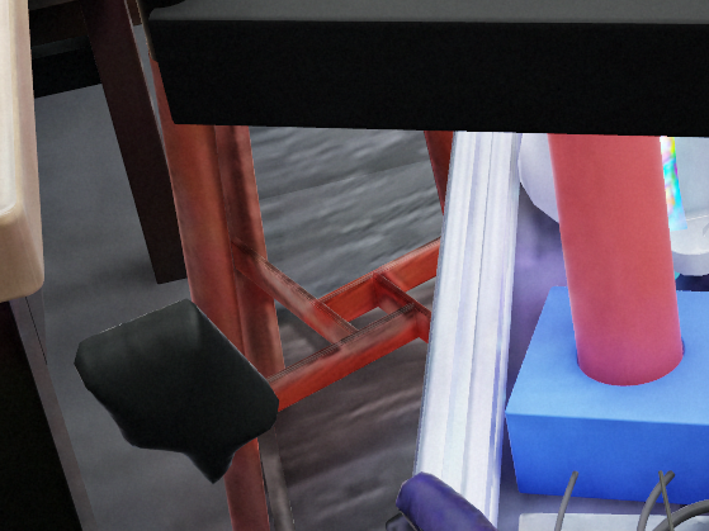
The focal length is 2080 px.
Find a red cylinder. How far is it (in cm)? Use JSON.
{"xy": [628, 317], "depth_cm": 70.8}
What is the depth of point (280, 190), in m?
2.635
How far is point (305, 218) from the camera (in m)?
2.567
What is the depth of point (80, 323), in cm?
245.6
